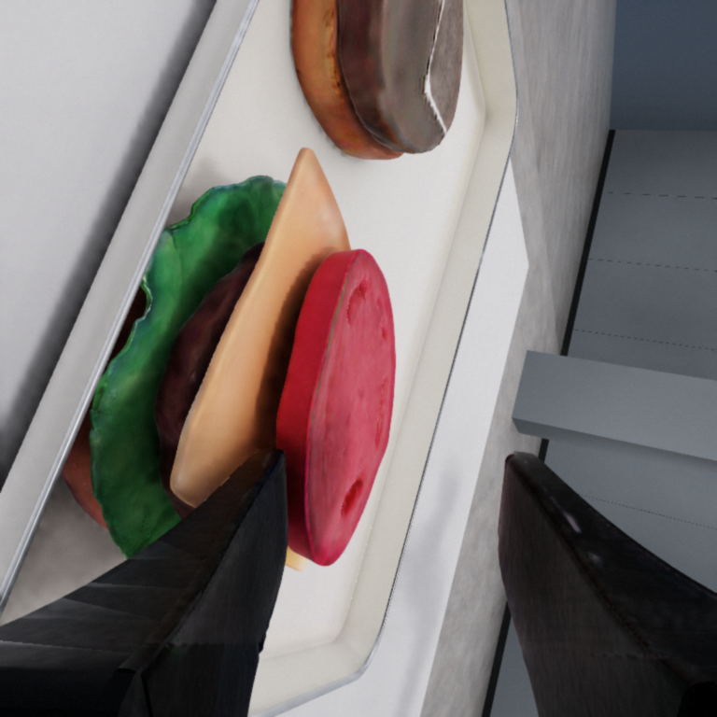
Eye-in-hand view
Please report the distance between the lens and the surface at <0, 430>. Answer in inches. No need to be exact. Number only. 5
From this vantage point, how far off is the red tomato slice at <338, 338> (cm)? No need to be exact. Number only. 13
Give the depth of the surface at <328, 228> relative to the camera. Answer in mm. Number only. 153
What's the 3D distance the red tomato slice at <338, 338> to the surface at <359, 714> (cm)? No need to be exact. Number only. 36
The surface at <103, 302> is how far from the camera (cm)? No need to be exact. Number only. 13
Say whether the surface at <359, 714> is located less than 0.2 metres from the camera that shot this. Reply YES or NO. NO
